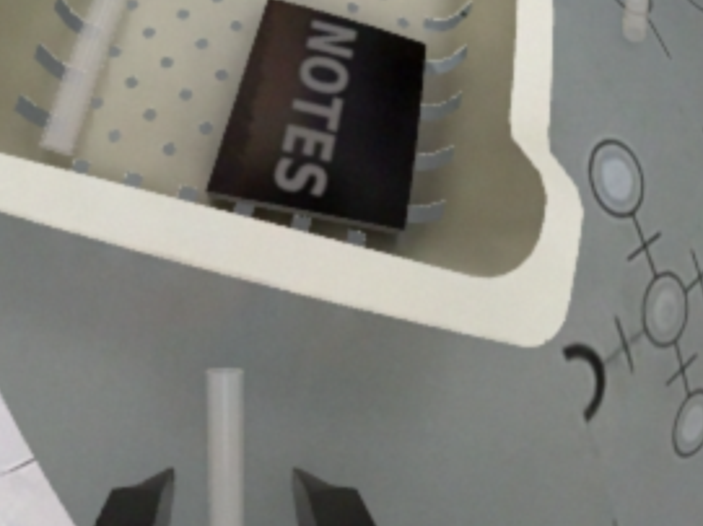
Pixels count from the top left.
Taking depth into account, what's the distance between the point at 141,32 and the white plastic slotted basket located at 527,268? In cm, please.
16.2 cm
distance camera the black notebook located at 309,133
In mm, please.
174 mm
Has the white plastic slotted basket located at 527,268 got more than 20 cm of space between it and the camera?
no
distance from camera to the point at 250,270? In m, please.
0.103 m
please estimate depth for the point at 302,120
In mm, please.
173 mm
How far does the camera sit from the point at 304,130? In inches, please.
6.8 in
